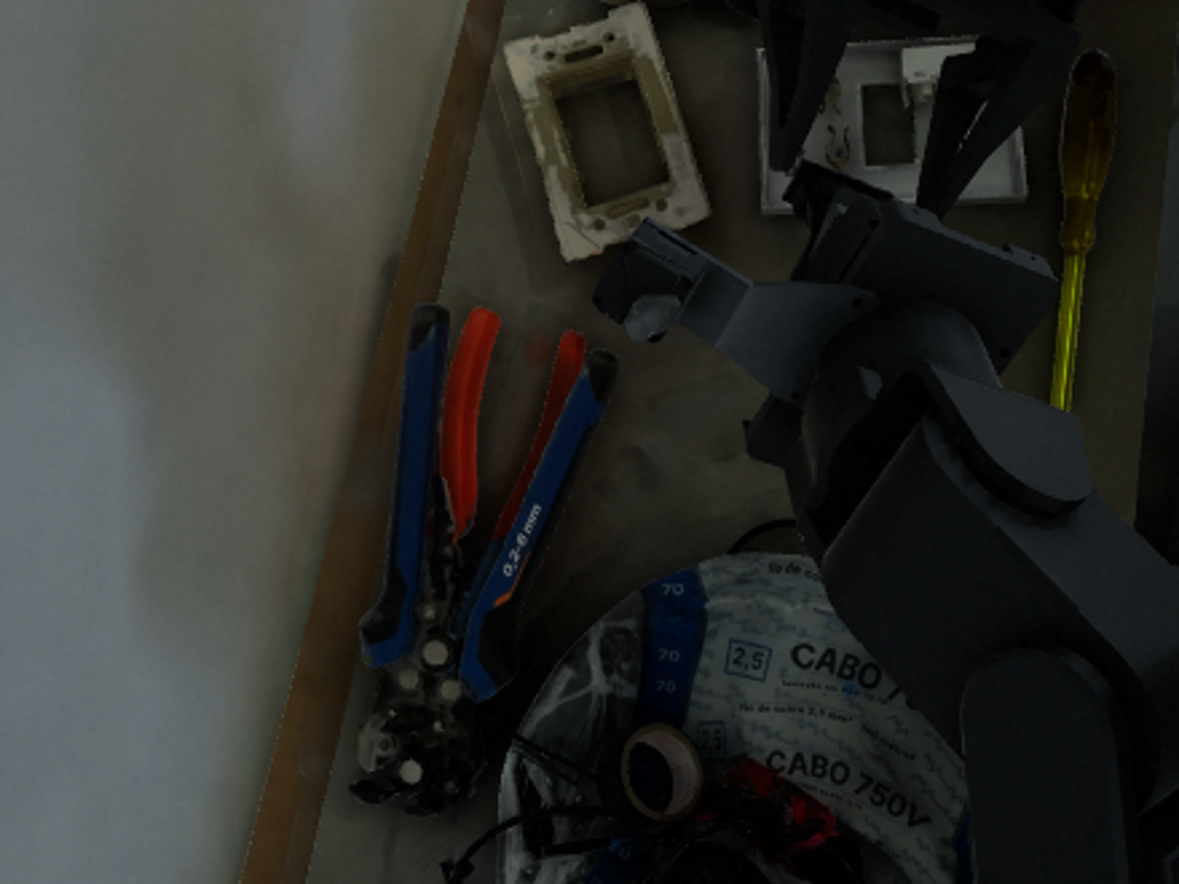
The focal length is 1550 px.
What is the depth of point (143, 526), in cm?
53.1
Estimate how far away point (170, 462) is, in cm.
54.4
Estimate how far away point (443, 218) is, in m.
0.77
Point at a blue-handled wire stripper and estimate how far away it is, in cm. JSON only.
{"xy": [424, 668], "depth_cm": 65.1}
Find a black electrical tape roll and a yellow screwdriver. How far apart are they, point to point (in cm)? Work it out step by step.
Black electrical tape roll: at (681, 762), depth ~ 62.9 cm
Yellow screwdriver: at (1097, 119), depth ~ 71.1 cm
Difference across the image ~ 32.9 cm
Depth difference = 71.1 - 62.9 = 8.2 cm
Distance = sqrt(difference across the image**2 + depth difference**2) = sqrt(32.9**2 + 8.2**2) = 33.9 cm
